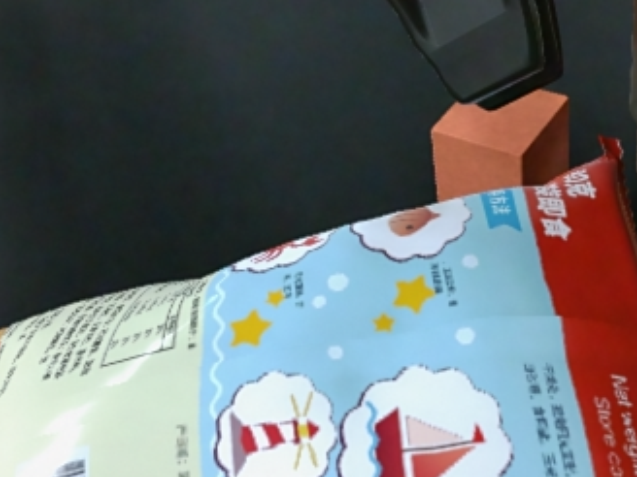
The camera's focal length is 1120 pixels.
1. Compared with the point at (239,82), is the point at (587,394) closer to the camera? Yes or no?
yes
2. I'd like the distance from the camera to the point at (109,18). Measure in cm.
about 55 centimeters
3. What's the depth to the point at (327,445), in cm?
about 24 centimeters
4. Depth estimate for the point at (348,140), please. Measure in cm.
about 45 centimeters
5. Where along the depth axis is the point at (167,97), counting from the camera, in cm?
about 49 centimeters
6. If you stretched a string from the point at (426,406) straight to the point at (327,445), how long would it be, in cm?
about 2 centimeters
7. Could you estimate how far the point at (426,406) is from the camera, in cm?
about 25 centimeters
